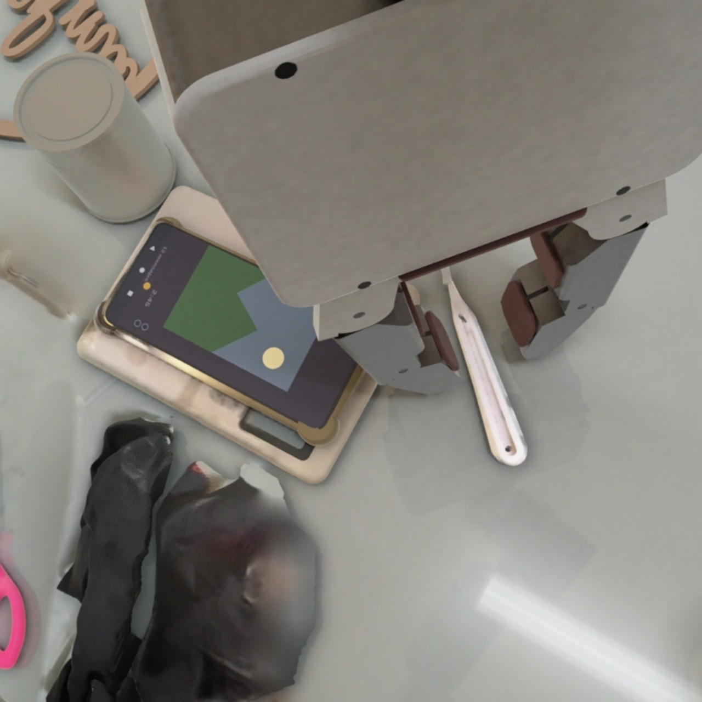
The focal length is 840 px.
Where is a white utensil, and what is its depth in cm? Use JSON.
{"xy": [492, 411], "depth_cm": 45.4}
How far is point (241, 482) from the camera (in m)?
0.458
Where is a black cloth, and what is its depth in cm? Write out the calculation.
Pixel: (231, 532)
Edges: (75, 557), (314, 581)
Size in pixels = √((314 − 75)² + (581 − 557)²) = 240 px
True size ≈ 12.8 cm
Depth = focal length × true size ÷ size in pixels = 840 × 12.8 ÷ 240 = 44.8 cm
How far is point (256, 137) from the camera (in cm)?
20.5
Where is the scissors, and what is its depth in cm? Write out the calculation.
Pixel: (18, 635)
Edges: (12, 582), (12, 666)
Size in pixels = 666 − 582 = 84 px
True size ≈ 4.4 cm
Depth = focal length × true size ÷ size in pixels = 840 × 4.4 ÷ 84 = 44.0 cm
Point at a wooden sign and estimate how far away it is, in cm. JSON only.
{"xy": [136, 79], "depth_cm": 57.2}
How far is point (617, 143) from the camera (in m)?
0.263
